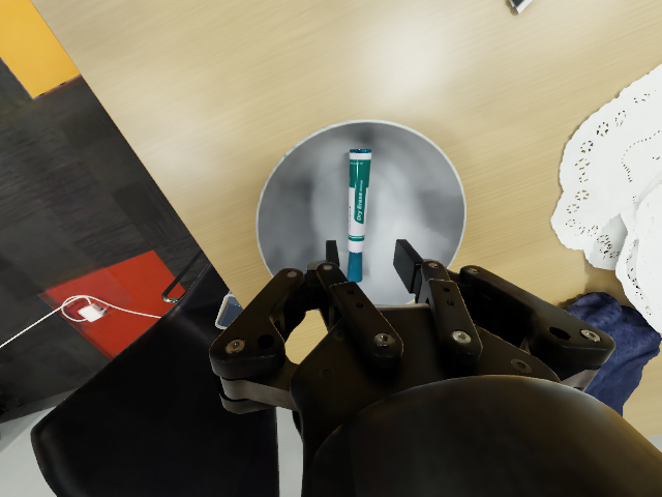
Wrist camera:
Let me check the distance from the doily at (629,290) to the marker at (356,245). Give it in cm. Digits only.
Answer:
32.2
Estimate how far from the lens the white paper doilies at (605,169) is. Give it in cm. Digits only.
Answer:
24.2
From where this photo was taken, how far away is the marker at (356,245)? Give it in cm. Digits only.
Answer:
23.4
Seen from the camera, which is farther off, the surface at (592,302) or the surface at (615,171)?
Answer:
surface at (592,302)
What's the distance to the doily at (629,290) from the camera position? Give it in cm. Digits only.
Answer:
27.2
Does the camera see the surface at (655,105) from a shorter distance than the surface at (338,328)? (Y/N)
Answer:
N.
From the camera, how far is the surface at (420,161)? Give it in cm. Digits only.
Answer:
20.2
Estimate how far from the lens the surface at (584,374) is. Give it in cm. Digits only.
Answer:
8.2
